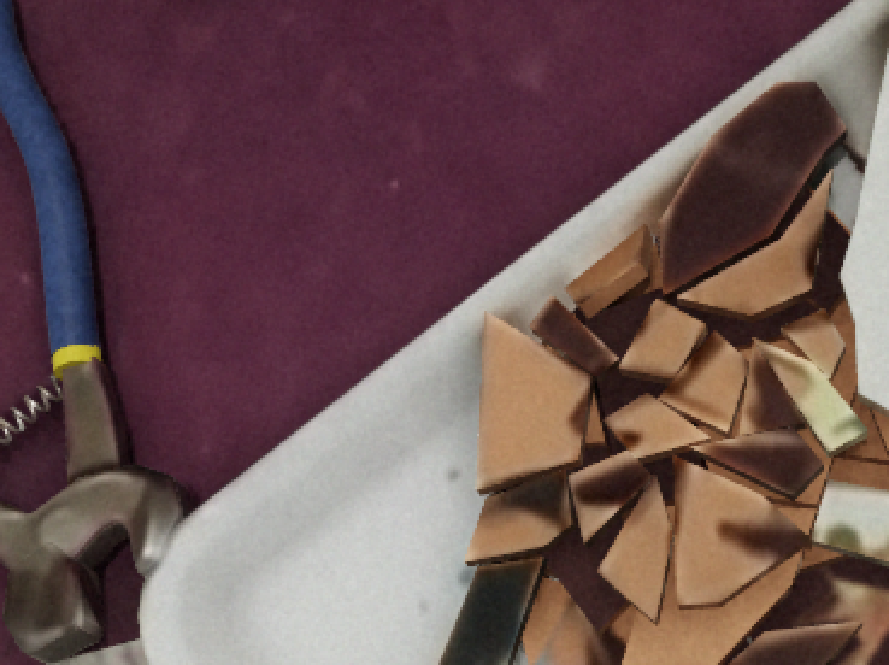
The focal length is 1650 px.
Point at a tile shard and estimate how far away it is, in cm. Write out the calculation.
Location: (654, 355)
Edges: (646, 380), (683, 313)
Size in pixels = √((683 − 646)² + (380 − 313)²) = 77 px
Real size ≈ 1.8 cm
Depth = focal length × real size / size in pixels = 1650 × 1.8 / 77 = 38.6 cm
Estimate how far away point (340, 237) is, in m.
0.445
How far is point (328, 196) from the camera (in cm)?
45.0
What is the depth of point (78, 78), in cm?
48.2
